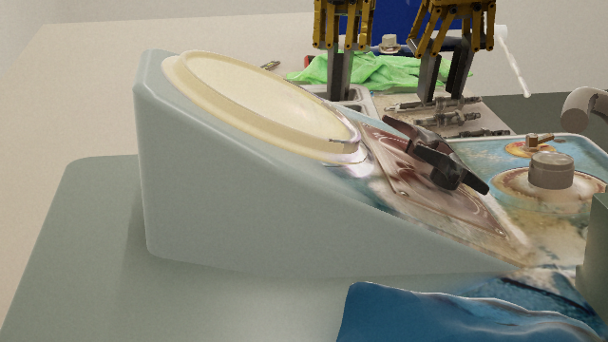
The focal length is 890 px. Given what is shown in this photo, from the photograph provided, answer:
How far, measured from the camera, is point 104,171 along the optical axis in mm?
706

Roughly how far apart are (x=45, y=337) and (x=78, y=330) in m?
0.018

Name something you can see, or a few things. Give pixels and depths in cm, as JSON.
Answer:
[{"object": "steel injector", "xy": [446, 104], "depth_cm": 122.9}]

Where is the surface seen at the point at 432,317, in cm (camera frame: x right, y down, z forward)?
(6.6, 7.5, 45.6)

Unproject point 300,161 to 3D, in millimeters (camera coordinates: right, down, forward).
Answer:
(-2, -5, 530)

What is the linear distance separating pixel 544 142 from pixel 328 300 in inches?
11.99

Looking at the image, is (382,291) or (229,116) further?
(229,116)

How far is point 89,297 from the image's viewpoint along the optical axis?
516mm

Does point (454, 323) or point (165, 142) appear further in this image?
point (165, 142)

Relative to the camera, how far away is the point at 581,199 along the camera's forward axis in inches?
24.57

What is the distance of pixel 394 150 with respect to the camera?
0.653m

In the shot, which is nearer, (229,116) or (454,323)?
(454,323)

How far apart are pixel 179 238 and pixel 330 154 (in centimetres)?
10.8

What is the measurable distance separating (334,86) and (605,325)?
2.444 ft

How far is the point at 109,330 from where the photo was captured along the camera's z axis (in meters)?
0.482

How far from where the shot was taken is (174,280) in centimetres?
53.3

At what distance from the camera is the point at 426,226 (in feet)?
1.728

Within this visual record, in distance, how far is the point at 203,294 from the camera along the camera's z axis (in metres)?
0.516
